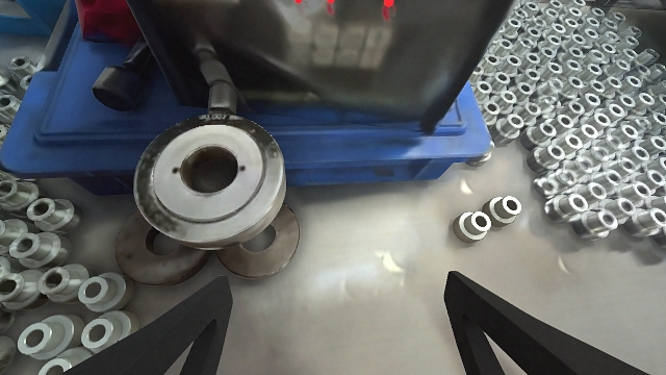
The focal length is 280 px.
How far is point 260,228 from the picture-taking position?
0.575 ft

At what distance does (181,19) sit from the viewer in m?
0.156

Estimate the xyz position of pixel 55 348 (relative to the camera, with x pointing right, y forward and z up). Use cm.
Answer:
(-19.8, 20.1, -11.5)

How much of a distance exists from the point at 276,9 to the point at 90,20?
0.597 feet

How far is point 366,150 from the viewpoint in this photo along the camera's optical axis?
0.230 meters

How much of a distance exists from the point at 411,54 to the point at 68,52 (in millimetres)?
277

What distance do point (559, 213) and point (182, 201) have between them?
34.5 cm

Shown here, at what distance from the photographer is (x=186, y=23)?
0.158m

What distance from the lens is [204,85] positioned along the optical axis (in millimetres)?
203

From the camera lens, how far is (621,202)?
0.289 metres

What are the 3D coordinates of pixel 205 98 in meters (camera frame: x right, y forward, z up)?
(-0.097, 0.215, 0.068)

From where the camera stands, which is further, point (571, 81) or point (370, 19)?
point (571, 81)

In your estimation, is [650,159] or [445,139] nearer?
[445,139]

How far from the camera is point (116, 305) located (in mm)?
218

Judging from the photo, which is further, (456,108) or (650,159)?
(650,159)

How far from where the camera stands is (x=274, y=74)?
7.49 inches

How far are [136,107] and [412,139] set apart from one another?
0.221m

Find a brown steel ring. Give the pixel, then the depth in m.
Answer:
[175,267], 0.231 m

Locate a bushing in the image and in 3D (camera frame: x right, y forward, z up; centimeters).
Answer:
[549,181], at (23.2, 30.2, 0.6)
